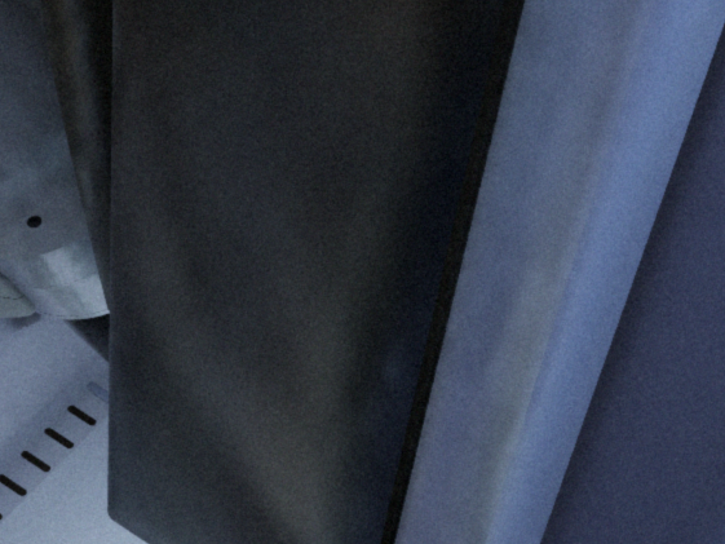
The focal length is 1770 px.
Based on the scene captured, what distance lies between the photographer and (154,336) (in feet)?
1.675

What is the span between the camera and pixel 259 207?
1.458 feet

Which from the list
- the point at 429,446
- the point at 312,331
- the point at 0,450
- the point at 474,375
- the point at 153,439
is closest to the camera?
the point at 474,375

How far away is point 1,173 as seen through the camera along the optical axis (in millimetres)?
591

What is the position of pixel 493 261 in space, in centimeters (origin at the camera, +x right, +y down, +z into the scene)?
(2.7, -0.2, 36.4)

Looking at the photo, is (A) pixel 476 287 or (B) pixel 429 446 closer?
(A) pixel 476 287

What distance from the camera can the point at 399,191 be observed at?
410mm

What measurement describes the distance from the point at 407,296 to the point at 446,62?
0.249ft

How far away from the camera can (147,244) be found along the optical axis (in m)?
0.483

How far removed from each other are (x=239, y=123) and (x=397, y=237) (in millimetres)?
48

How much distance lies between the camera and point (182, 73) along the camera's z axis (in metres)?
0.429

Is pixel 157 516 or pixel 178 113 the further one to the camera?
pixel 157 516

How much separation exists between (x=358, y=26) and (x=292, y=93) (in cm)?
3.2

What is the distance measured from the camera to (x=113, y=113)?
0.457 meters

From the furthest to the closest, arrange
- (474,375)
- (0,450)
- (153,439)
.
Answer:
(0,450) > (153,439) > (474,375)

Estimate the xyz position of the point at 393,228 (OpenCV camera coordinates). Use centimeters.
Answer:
(0.7, -1.0, 41.9)

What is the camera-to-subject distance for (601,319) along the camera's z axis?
40.7cm

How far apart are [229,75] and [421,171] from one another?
54mm

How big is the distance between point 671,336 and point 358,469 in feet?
0.325

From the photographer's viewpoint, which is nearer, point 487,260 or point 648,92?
point 648,92

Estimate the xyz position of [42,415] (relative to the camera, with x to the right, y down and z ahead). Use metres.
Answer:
(-0.149, 0.067, 0.825)

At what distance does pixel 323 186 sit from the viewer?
425 millimetres

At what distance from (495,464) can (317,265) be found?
73mm
